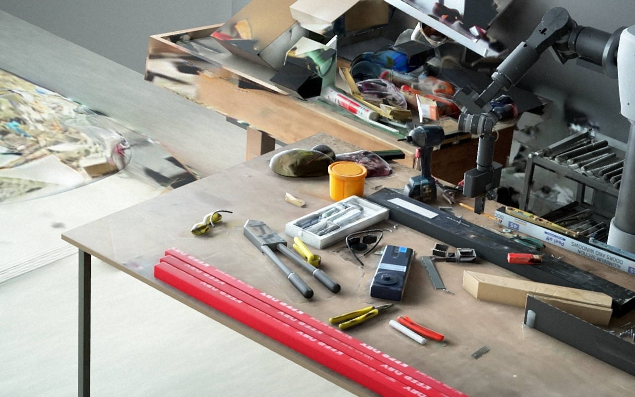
The image puts the long dark beam at column 492, row 243 at a depth of 4.6 meters.
The image puts the long metal profile at column 574, row 242 at a depth of 4.6 meters.
The image puts pixel column 483, row 331 at a depth of 4.1 meters.
The image puts pixel column 96, row 374 at a depth of 5.4 meters.
The image puts the cordless drill at column 434, row 134 at a depth of 4.8 meters.
